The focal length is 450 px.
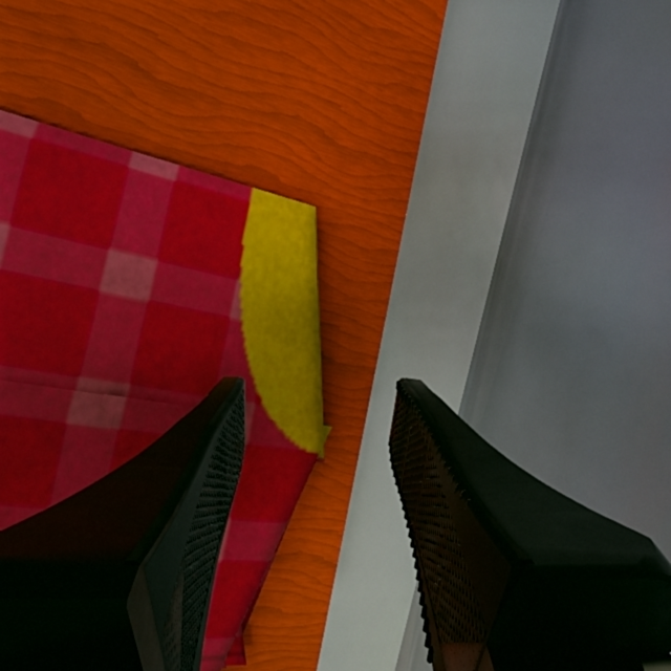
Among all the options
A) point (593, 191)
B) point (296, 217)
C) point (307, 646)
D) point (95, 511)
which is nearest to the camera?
point (95, 511)

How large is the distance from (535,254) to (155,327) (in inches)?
9.24

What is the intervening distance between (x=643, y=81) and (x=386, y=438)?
242 millimetres

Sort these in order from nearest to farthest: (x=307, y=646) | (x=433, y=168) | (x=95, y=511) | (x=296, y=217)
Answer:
(x=95, y=511) < (x=296, y=217) < (x=307, y=646) < (x=433, y=168)

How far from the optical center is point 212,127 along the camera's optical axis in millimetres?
155

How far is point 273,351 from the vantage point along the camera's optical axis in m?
0.155

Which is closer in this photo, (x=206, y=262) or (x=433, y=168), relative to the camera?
(x=206, y=262)

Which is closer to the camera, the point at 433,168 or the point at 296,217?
the point at 296,217

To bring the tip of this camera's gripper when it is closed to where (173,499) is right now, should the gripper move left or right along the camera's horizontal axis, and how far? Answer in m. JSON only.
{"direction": "left", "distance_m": 0.019}

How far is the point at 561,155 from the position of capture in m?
0.281

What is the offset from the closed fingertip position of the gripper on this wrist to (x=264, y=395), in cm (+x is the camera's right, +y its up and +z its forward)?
(-2.0, -0.2, 3.1)

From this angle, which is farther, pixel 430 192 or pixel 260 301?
pixel 430 192

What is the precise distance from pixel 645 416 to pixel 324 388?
0.466 ft

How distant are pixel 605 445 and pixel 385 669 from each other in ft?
0.701

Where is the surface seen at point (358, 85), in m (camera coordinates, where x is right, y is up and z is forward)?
(0.008, 0.093, 0.170)

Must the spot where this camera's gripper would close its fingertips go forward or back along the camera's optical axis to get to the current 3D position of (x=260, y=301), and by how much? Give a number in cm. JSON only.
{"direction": "forward", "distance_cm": 3.1}

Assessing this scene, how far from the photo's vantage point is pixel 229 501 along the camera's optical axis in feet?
0.350

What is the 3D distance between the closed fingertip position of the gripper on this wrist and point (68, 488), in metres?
0.080

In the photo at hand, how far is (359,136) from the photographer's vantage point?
0.171 metres

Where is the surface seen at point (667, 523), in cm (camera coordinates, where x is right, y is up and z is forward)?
(13.2, -7.5, 18.1)

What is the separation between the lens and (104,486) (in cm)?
6.7

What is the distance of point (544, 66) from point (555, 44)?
14 mm

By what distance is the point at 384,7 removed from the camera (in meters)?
0.171

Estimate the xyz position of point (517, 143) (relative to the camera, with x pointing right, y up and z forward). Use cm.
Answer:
(12.1, 12.8, 30.1)

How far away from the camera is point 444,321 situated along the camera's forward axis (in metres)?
0.295

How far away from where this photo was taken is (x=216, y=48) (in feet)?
0.504

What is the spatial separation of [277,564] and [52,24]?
197 mm
